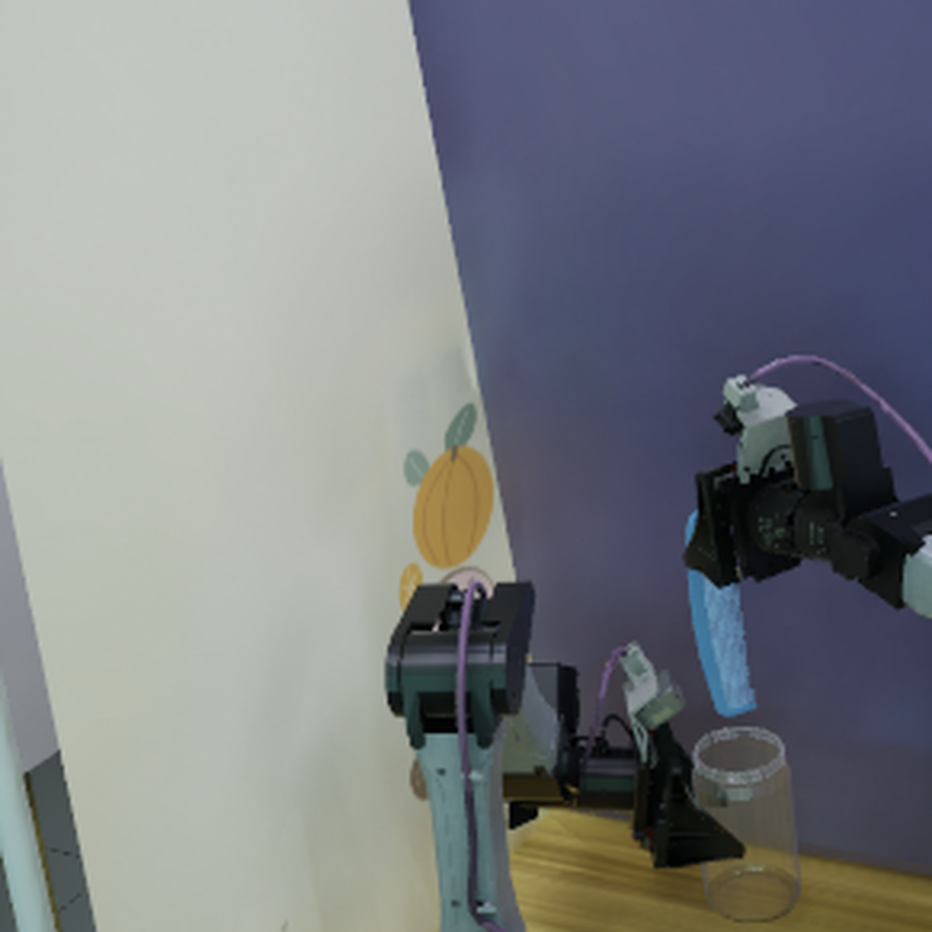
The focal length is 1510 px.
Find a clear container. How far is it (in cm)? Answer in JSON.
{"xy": [751, 885], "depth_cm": 138.4}
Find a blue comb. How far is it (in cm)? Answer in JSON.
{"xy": [706, 635], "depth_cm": 135.7}
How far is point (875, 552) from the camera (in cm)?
110.3
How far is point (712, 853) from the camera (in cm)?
137.1
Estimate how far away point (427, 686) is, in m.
1.10
